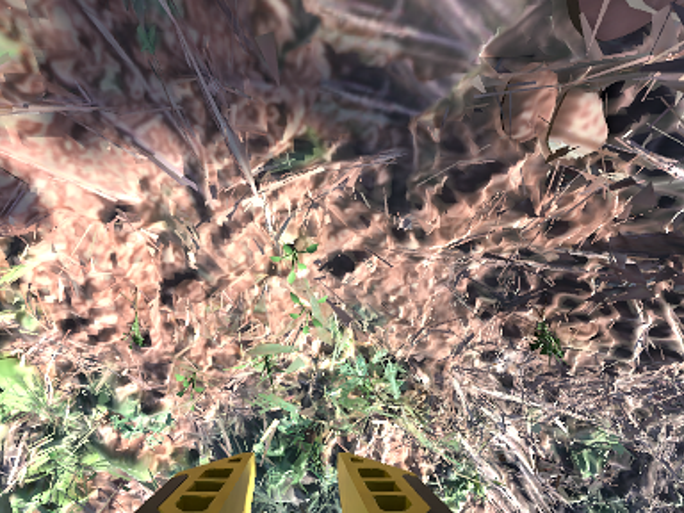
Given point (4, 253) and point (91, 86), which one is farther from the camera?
point (4, 253)

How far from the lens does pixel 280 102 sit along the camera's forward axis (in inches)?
7.56

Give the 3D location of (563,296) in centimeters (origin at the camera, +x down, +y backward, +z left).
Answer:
(3.4, -28.6, -18.3)

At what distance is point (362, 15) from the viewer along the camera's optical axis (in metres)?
0.173

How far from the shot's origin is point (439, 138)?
0.680ft

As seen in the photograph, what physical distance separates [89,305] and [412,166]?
0.298 meters

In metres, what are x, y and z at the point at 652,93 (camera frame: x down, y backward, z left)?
(-0.090, -0.194, -0.168)

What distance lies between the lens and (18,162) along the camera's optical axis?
0.181 m

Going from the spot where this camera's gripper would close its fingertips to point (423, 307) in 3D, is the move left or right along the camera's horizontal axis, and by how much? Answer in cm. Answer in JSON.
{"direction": "right", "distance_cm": 9.5}

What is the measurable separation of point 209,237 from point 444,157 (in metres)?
0.188

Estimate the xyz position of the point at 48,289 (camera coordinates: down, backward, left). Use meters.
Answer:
(0.030, -0.238, 0.265)

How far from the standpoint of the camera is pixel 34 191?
0.627 feet

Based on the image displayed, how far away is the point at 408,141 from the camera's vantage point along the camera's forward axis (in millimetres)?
206

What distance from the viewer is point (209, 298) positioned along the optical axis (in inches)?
10.31

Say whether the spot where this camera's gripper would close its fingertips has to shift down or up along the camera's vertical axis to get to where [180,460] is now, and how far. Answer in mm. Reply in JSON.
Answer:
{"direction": "down", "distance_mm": 142}

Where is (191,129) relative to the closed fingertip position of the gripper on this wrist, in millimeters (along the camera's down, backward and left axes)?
(-186, -58, 83)

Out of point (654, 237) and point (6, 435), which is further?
point (6, 435)

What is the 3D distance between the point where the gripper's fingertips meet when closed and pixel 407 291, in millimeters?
181

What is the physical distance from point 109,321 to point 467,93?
0.336 m

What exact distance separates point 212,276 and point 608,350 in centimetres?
37.9

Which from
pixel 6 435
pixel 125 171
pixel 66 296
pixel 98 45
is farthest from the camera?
pixel 6 435

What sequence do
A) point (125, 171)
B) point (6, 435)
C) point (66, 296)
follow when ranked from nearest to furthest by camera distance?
point (125, 171), point (66, 296), point (6, 435)

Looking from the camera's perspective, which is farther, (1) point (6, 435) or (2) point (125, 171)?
(1) point (6, 435)

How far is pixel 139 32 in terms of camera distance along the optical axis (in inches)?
6.21

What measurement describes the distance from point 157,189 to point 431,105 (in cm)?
20.6

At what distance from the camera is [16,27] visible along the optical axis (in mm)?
151

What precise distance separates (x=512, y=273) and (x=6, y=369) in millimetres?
469
